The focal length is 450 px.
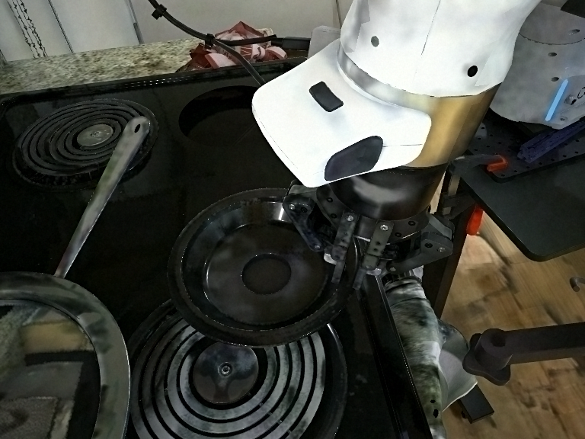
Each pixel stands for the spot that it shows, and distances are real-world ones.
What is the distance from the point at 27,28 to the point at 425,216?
1277 millimetres

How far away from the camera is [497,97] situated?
0.836 m

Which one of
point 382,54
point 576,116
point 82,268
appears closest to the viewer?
point 382,54

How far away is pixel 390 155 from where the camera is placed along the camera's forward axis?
231mm

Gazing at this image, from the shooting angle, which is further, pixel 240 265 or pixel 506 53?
pixel 240 265

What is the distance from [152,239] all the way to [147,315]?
4.33 inches

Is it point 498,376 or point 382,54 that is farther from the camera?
point 498,376

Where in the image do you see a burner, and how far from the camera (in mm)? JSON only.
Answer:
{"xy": [236, 376], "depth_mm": 424}

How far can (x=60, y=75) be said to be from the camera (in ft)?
3.221

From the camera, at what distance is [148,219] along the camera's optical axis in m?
0.588

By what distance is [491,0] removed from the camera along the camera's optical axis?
0.574ft

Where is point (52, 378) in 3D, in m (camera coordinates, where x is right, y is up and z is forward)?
(-0.204, -0.135, 0.383)

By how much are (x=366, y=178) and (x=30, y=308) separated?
362mm

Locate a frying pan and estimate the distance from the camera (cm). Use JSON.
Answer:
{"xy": [125, 154], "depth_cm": 51.6}

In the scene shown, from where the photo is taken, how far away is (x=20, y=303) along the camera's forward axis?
44.4cm

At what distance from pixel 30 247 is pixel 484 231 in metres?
1.556

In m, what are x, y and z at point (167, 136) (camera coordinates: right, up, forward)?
(-0.195, 0.130, 0.707)

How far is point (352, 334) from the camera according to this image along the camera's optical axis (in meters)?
0.460

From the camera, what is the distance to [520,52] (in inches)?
30.13
